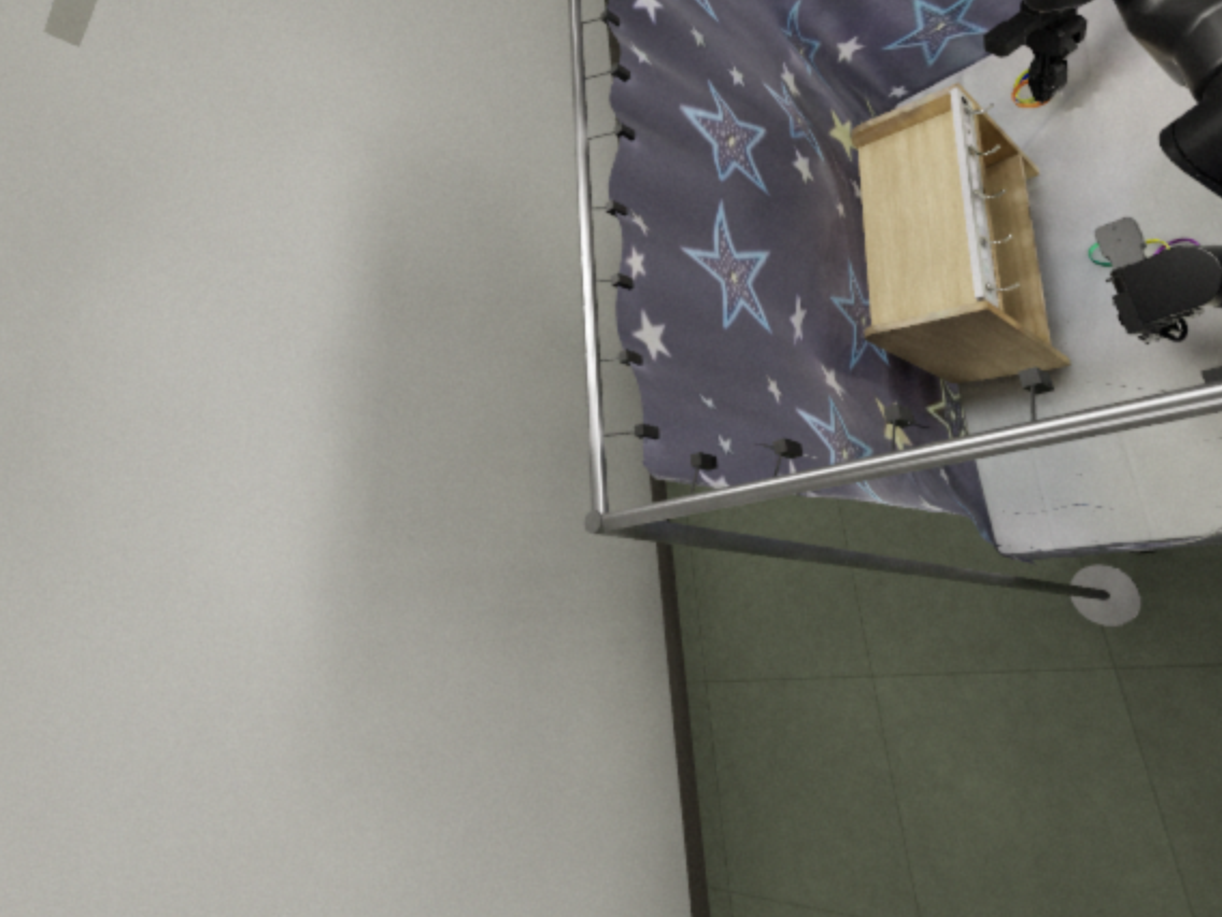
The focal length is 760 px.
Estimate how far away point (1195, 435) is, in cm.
119.3
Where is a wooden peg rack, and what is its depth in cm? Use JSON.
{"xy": [951, 252], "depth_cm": 122.9}
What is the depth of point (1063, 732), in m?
1.819
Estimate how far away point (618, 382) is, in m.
2.977
